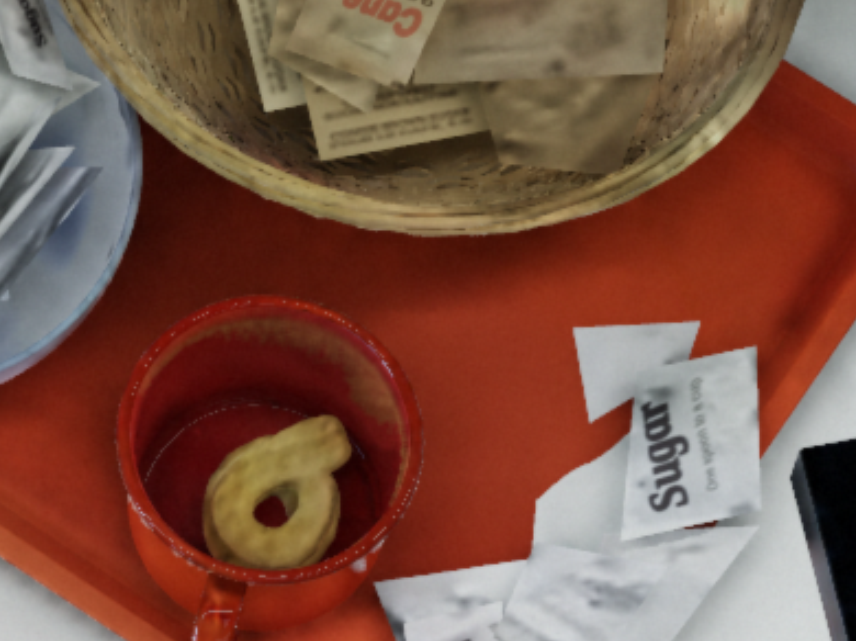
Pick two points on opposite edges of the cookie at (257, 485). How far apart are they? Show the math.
True span: about 4.1 cm
Endpoints: (211, 477), (340, 500)
Span in pixels = sqrt((340 - 211)^2 + (500 - 477)^2) = 131 px
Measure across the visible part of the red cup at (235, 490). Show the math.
True span: about 9.8 cm
Endpoints: (132, 528), (423, 423)
Span in pixels = sqrt((423 - 132)^2 + (528 - 423)^2) = 309 px
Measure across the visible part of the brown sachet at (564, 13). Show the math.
True span: about 7.1 cm
Endpoints: (437, 20), (667, 9)
Span in pixels = sqrt((667 - 437)^2 + (20 - 9)^2) = 230 px
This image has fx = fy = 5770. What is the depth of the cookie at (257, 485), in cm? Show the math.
Distance = focal length * true span / span in pixels = 5770 * 4.1 / 131 = 180.6 cm
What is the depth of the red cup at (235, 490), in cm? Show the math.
Distance = focal length * true span / span in pixels = 5770 * 9.8 / 309 = 183.0 cm
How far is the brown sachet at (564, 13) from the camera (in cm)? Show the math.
Distance = focal length * true span / span in pixels = 5770 * 7.1 / 230 = 178.1 cm
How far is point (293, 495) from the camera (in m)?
1.792
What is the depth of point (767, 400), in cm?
180.0
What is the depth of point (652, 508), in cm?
177.4
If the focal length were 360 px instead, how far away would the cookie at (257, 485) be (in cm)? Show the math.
Distance = focal length * true span / span in pixels = 360 * 4.1 / 131 = 11.3 cm
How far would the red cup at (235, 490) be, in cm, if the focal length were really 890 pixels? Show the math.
Distance = focal length * true span / span in pixels = 890 * 9.8 / 309 = 28.2 cm
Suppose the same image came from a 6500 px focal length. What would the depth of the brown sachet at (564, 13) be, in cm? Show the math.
Distance = focal length * true span / span in pixels = 6500 * 7.1 / 230 = 200.7 cm
